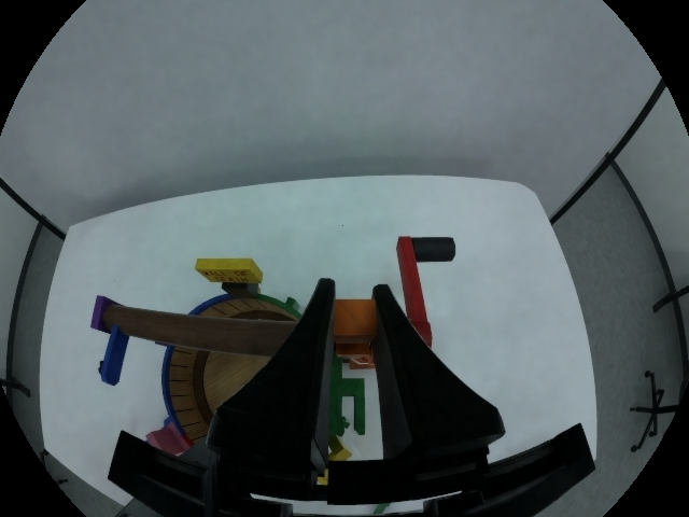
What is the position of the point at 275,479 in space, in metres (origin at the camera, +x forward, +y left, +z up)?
(0.041, 0.016, -0.052)

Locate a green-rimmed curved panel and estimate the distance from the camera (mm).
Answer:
[293, 306], 279 mm

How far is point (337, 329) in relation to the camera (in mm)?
89

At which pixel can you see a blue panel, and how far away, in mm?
(176, 369), 221 mm

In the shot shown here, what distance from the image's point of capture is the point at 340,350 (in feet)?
0.375

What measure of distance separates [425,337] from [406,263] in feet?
0.196

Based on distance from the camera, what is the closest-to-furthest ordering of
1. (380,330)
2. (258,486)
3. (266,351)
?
1. (258,486)
2. (380,330)
3. (266,351)

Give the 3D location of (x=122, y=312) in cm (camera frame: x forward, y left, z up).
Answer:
(15.3, 19.0, -4.7)

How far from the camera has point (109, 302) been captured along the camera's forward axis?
0.524 feet

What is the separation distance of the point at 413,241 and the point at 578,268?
70.15 inches

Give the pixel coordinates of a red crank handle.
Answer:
[431, 250]

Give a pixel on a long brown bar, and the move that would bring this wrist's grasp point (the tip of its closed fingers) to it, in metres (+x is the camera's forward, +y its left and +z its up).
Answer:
(269, 338), offset (0.042, 0.051, -0.033)

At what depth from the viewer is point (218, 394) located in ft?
0.852

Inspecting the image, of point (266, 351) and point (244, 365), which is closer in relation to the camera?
point (266, 351)

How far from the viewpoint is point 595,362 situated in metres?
0.889

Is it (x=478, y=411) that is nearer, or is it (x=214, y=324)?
(x=478, y=411)

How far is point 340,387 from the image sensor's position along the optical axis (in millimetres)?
134

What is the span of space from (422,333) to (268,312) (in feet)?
0.662

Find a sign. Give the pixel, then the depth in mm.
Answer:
[244,274], 197 mm

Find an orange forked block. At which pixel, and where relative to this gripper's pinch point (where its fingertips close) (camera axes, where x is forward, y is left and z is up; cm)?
[356,319], offset (-1.6, -0.1, -0.5)

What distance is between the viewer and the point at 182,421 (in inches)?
7.48

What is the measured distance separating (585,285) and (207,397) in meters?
1.942

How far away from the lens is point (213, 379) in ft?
0.878
